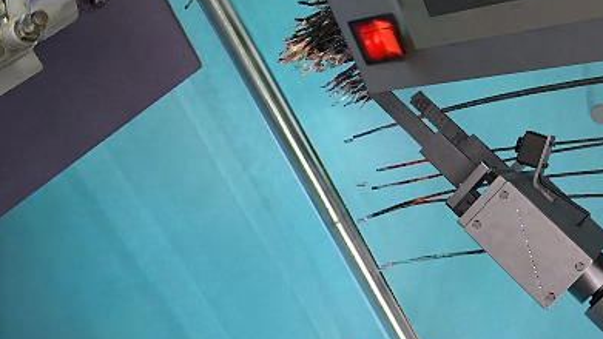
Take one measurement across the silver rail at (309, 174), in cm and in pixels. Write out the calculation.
Real size: about 4.5 cm
Edge pixels: (297, 181), (325, 166)
Apparent size = sqrt((325 - 297)^2 + (181 - 166)^2) = 32 px
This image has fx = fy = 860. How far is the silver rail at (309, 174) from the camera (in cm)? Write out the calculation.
Distance = focal length * real size / apparent size = 860 * 4.5 / 32 = 120.9 cm
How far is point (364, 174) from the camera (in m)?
1.625
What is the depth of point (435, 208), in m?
1.783
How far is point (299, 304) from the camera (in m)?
1.461
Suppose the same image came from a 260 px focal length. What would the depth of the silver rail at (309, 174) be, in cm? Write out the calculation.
Distance = focal length * real size / apparent size = 260 * 4.5 / 32 = 36.6 cm
